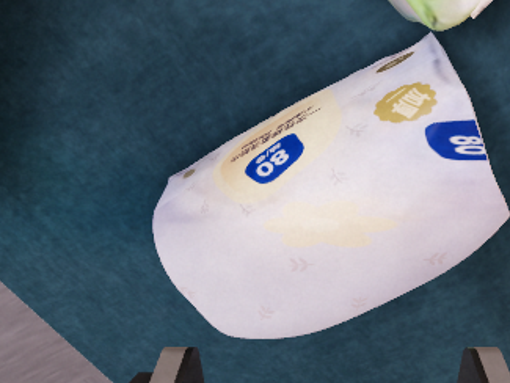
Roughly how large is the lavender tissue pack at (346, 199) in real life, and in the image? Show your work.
Physical size ~ 19.2 cm
Opposite edges: (178, 288), (480, 130)
Size in pixels = sqrt((480 - 178)**2 + (288 - 130)**2) = 341 px
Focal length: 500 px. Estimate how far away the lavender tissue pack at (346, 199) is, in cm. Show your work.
Depth = focal length * physical size / size in pixels = 500 * 19.2 / 341 = 28.2 cm
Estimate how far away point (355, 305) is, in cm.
28.8
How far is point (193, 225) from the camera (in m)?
0.288
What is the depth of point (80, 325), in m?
0.431
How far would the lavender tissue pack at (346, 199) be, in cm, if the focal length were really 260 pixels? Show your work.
Depth = focal length * physical size / size in pixels = 260 * 19.2 / 341 = 14.6 cm
